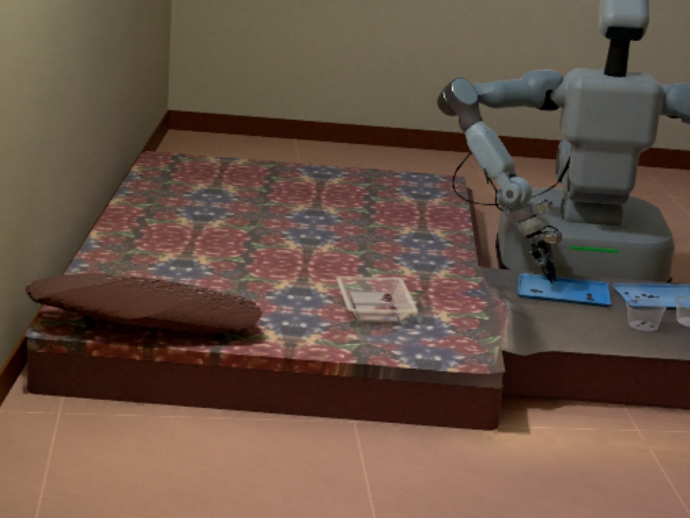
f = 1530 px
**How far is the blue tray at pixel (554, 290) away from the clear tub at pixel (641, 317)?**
Straight line: 0.38 m.

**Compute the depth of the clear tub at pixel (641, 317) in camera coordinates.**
That's 4.50 m.

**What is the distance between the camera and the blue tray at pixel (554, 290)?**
Somewhere near 4.81 m.

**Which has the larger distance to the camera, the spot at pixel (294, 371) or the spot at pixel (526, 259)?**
Farther: the spot at pixel (526, 259)

